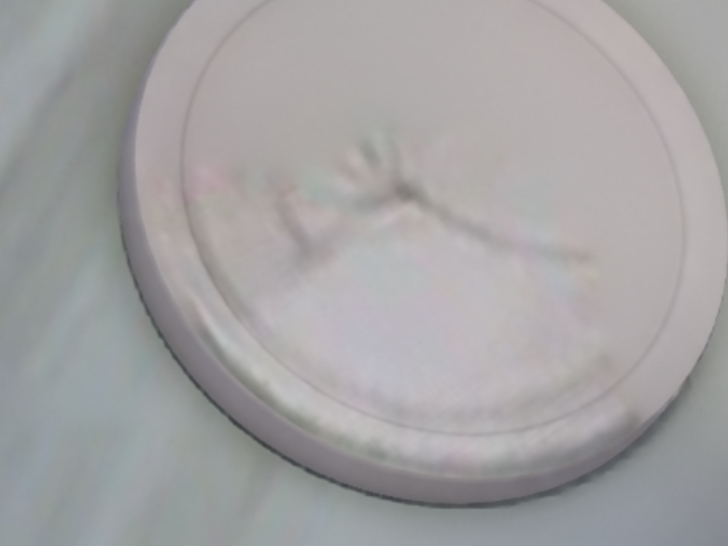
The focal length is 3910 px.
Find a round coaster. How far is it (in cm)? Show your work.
Location: (339, 151)
Edges: (144, 74), (703, 353)
Size in pixels = sqrt((703 - 144)^2 + (353 - 74)^2) = 625 px
True size: about 7.9 cm
Depth = focal length * true size / size in pixels = 3910 * 7.9 / 625 = 49.4 cm
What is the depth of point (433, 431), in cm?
47.9
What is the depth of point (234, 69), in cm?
49.2
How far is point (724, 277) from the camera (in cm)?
50.2
